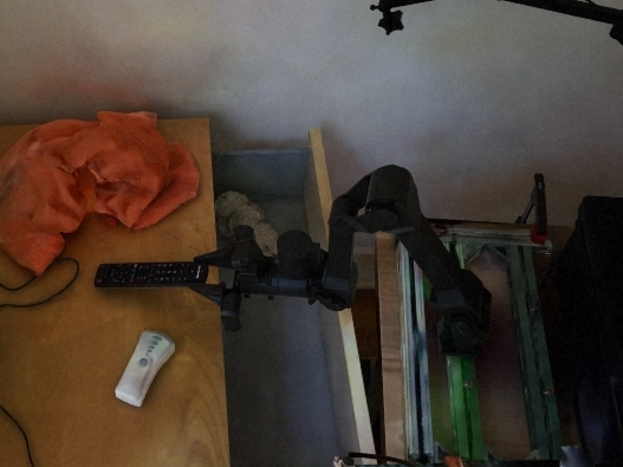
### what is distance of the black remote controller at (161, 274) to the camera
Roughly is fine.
1.3 m

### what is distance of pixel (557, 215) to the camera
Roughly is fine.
2.2 m

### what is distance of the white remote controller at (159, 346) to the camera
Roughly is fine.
1.3 m

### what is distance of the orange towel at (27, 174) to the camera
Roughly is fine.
1.4 m

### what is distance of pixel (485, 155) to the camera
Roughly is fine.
2.0 m

